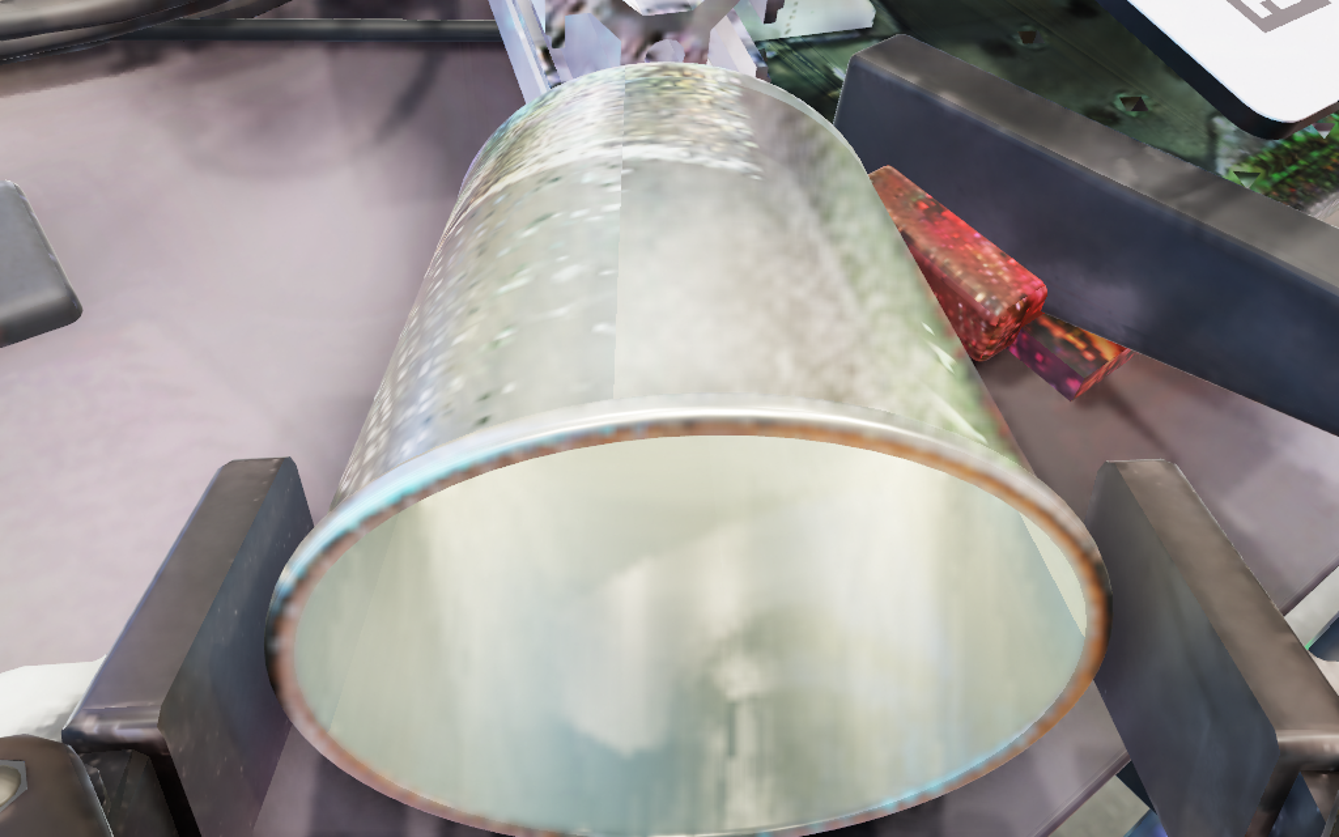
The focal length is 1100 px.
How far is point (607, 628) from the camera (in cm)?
13.7
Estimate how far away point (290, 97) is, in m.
0.20
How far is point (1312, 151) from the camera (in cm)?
20.3
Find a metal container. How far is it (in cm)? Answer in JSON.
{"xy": [621, 399], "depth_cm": 7.4}
